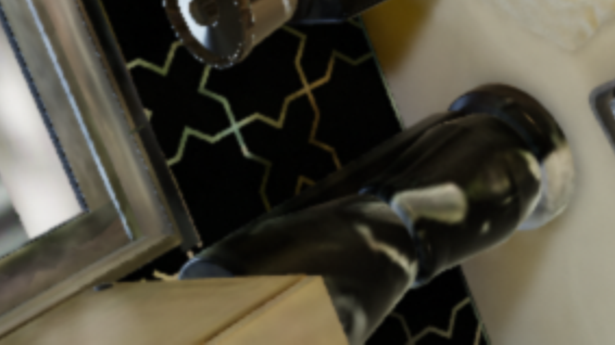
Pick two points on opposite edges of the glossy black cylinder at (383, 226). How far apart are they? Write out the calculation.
Physical size ≈ 14.9 cm
Opposite edges: (346, 165), (419, 286)
Size in the image = √((419 − 346)² + (286 − 165)²) = 141 px
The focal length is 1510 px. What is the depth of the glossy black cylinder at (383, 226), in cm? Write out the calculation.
Depth = focal length × physical size / size in the image = 1510 × 14.9 / 141 = 159.6 cm
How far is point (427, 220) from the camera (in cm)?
148.0
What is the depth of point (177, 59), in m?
1.580
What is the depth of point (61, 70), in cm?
155.4
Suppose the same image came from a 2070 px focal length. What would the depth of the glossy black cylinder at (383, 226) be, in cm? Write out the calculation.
Depth = focal length × physical size / size in the image = 2070 × 14.9 / 141 = 218.7 cm
